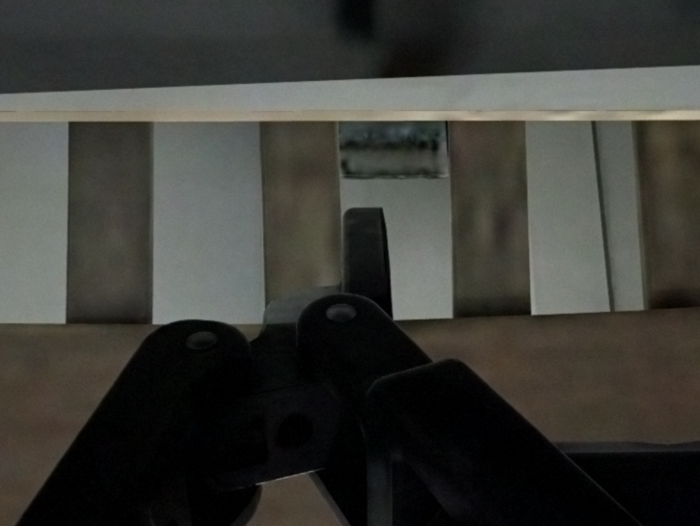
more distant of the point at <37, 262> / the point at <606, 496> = the point at <37, 262>
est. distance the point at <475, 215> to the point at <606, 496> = 22.0cm
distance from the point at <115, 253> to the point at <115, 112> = 8.8cm
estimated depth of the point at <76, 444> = 9.9cm
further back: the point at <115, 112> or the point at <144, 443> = the point at <115, 112>
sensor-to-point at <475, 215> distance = 29.9cm
